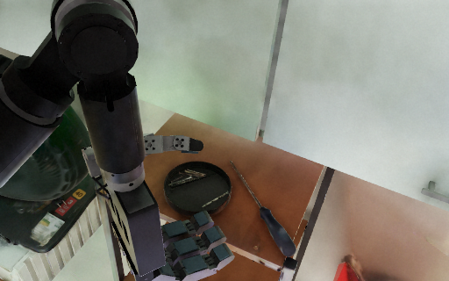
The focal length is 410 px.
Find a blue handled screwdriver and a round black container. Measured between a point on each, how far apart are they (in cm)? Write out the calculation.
Blue handled screwdriver: pixel (289, 248), depth ≈ 64.6 cm
Round black container: pixel (203, 193), depth ≈ 74.3 cm
Difference in the image plane ≈ 16.0 cm
Depth difference = 74.3 - 64.6 = 9.7 cm
Total distance = √(difference in the image plane² + depth difference²) = √(16.0² + 9.7²) = 18.7 cm
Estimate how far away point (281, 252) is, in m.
0.666
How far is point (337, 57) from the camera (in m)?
0.535
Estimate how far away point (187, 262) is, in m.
0.570
